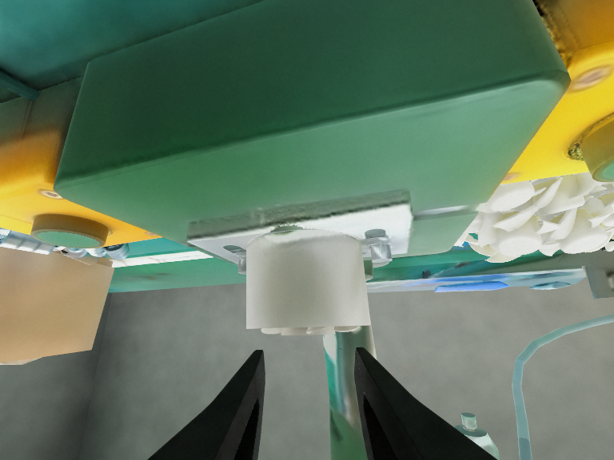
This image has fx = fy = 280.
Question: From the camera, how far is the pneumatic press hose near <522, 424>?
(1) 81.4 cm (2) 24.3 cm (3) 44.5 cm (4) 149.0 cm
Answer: 2

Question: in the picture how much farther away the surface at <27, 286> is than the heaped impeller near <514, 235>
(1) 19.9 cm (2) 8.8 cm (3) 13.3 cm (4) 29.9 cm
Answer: 3

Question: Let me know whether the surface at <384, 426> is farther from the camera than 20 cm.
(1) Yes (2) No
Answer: 2

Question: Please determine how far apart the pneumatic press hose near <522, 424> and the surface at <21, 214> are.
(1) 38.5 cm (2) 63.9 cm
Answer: 1

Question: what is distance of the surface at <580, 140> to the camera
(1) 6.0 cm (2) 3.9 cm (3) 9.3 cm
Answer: 3

